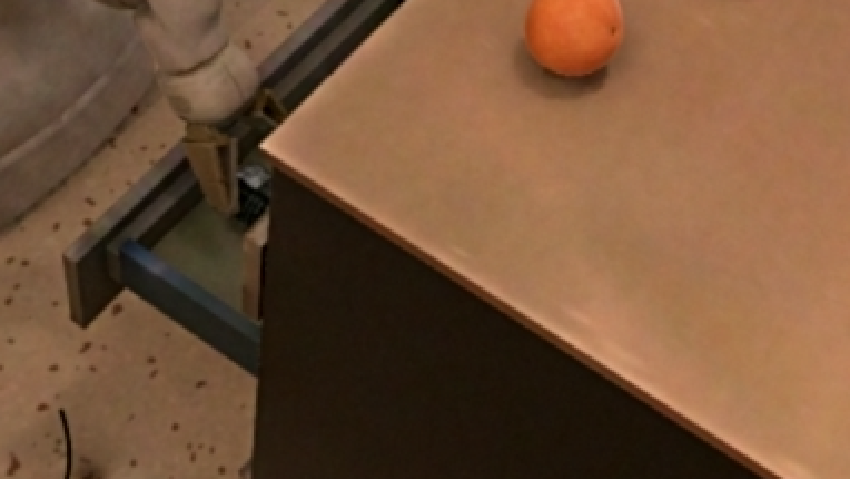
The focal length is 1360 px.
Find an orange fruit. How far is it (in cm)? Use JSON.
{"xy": [590, 25], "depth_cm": 105.4}
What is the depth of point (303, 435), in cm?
135.1
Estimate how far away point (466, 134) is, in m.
1.061
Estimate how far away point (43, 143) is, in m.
1.854
